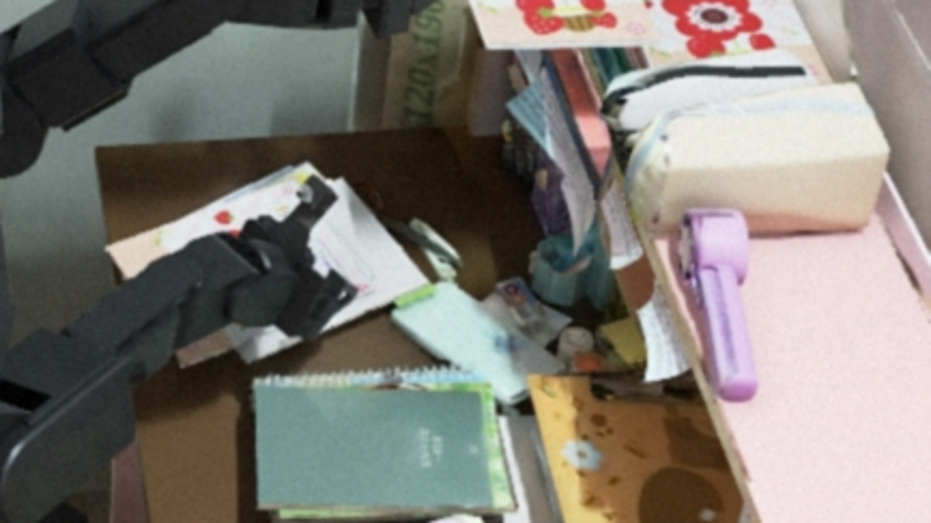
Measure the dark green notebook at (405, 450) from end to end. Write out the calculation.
True span: about 20.9 cm
Endpoints: (256, 448), (487, 452)
Span in pixels = sqrt((487 - 256)^2 + (452 - 448)^2) = 231 px
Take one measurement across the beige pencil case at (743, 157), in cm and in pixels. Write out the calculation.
True span: about 21.2 cm
Endpoints: (628, 161), (887, 154)
Span in pixels = sqrt((887 - 628)^2 + (161 - 154)^2) = 259 px
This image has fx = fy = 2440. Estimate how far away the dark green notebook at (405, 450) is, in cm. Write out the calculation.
Distance from the camera = focal length * true span / span in pixels = 2440 * 20.9 / 231 = 220.8 cm
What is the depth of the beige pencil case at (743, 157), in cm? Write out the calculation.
Distance from the camera = focal length * true span / span in pixels = 2440 * 21.2 / 259 = 199.7 cm
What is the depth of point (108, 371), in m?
1.95
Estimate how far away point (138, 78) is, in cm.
272.7
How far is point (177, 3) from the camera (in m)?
2.13
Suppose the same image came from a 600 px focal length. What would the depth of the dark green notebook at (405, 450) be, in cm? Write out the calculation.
Distance from the camera = focal length * true span / span in pixels = 600 * 20.9 / 231 = 54.3 cm
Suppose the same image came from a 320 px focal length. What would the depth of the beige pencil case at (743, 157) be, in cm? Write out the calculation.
Distance from the camera = focal length * true span / span in pixels = 320 * 21.2 / 259 = 26.2 cm
